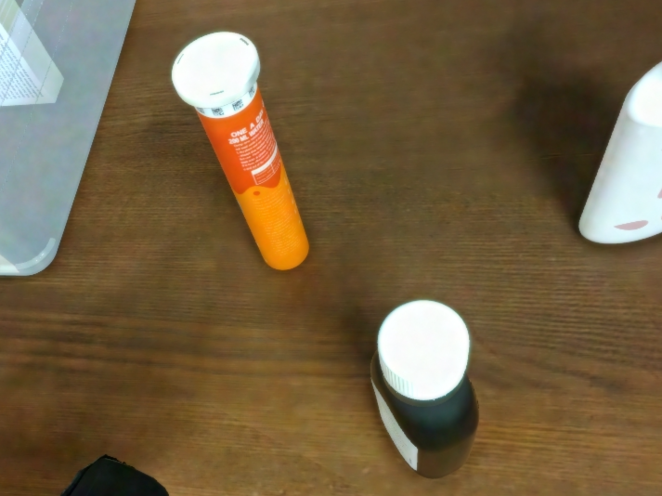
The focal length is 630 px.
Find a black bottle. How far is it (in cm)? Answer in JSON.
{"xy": [408, 419], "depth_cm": 23.5}
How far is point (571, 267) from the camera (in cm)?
32.5
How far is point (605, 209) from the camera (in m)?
0.298
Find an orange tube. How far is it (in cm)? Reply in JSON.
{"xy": [242, 134], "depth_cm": 25.8}
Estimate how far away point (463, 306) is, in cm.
32.9
